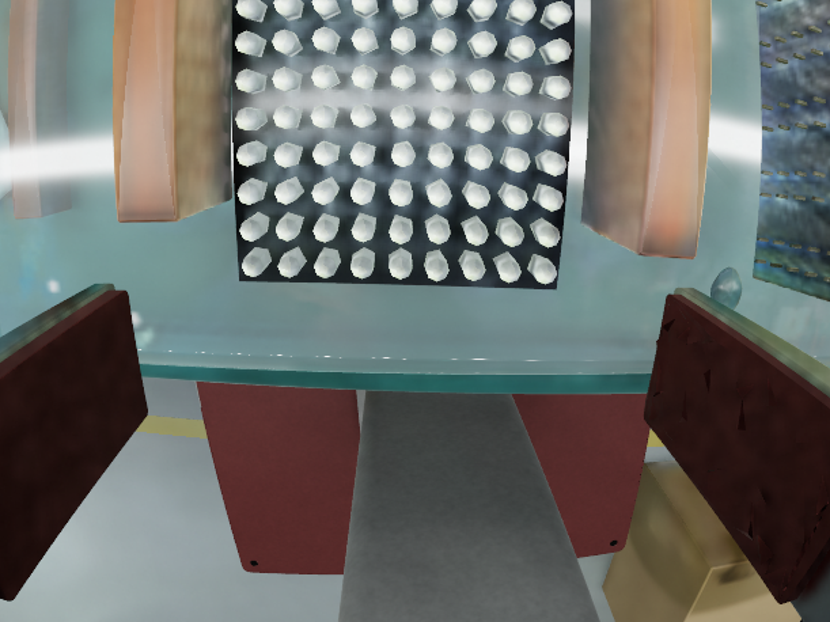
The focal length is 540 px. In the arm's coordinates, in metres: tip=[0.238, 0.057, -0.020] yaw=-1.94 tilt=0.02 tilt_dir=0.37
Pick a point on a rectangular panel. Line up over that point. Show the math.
Rectangular panel: pixel (446, 175)
Going straight down, the gripper lands at: (395, 286)
Offset right in the picture ≈ 0.010 m
Offset up in the picture ≈ 0.024 m
Picture right, in the arm's axes = (cos(yaw), sin(yaw)) = (cos(-1.94), sin(-1.94)) = (-0.361, -0.933)
Picture up, in the arm's axes = (-sin(yaw), cos(yaw)) = (0.933, -0.361)
Move = offset right * picture right + offset up * picture up = 0.010 * (-0.361, -0.933) + 0.024 * (0.933, -0.361) = (0.019, -0.018) m
Goal = tip + move = (0.238, 0.057) + (0.019, -0.018) = (0.257, 0.039) m
Distance to move = sqrt(0.019^2 + (-0.018)^2) = 0.026 m
Lined up before moving (within 0.02 m)? 0.026 >= 0.02, so no
